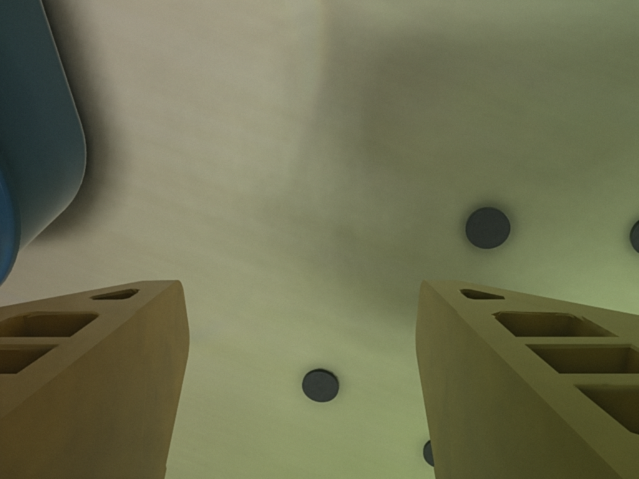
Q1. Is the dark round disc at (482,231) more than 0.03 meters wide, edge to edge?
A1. no

